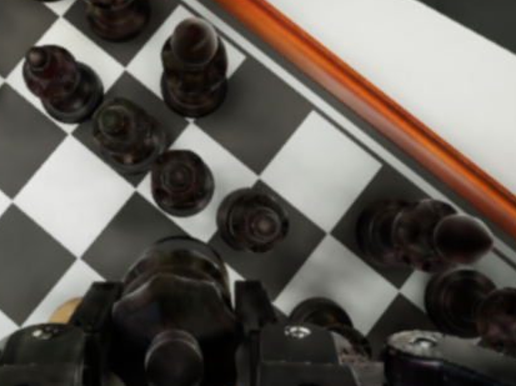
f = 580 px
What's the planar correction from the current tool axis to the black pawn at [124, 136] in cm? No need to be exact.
left 2; up 4

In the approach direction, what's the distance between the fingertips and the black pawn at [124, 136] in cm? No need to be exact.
7

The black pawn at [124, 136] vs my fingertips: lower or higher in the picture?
higher

